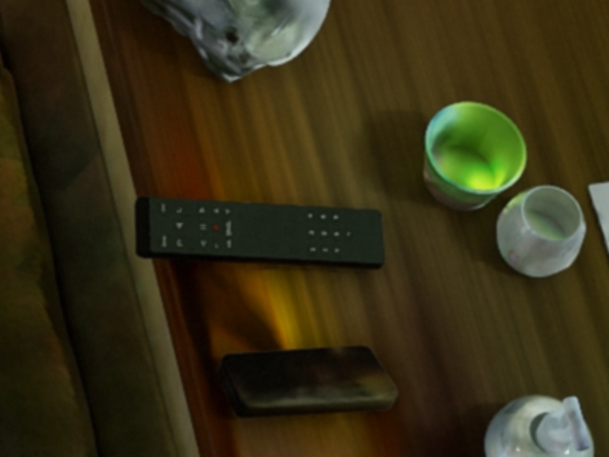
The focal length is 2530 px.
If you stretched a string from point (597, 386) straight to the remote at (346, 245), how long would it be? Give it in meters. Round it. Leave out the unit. 0.2
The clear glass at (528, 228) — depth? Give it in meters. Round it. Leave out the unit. 1.8
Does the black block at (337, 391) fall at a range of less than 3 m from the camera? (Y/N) Y
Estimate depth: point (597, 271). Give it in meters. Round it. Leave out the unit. 1.9
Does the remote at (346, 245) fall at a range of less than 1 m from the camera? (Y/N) N
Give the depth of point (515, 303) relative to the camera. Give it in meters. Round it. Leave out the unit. 1.8
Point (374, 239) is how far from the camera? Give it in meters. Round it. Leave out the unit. 1.8
